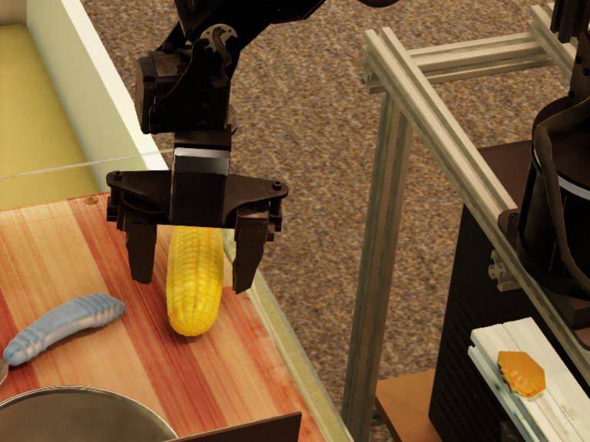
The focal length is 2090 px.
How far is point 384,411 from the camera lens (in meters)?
1.654

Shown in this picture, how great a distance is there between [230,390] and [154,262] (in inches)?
4.52

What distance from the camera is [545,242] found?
120.5cm

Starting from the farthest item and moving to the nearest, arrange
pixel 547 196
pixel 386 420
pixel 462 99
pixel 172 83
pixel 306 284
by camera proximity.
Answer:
1. pixel 462 99
2. pixel 306 284
3. pixel 386 420
4. pixel 547 196
5. pixel 172 83

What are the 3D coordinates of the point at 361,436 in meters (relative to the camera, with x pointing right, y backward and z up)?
(0.054, -1.691, -0.174)

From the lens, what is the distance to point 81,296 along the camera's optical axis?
1.196m

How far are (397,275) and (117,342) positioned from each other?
902mm

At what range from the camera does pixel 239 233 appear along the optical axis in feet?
3.786

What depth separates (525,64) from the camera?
1.495 m

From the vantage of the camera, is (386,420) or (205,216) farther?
(386,420)

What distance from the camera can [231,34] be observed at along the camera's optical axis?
106.3cm

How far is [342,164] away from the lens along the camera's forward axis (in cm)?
218.1

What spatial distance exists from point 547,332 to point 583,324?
0.643ft

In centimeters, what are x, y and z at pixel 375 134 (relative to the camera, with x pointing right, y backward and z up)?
(8.5, -222.6, 9.2)

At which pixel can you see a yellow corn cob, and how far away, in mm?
(193, 271), 1174 mm

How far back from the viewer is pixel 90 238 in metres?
1.237

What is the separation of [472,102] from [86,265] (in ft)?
3.695

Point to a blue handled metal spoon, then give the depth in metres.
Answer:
[95,311], 1.165 metres

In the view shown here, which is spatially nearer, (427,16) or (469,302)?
(469,302)
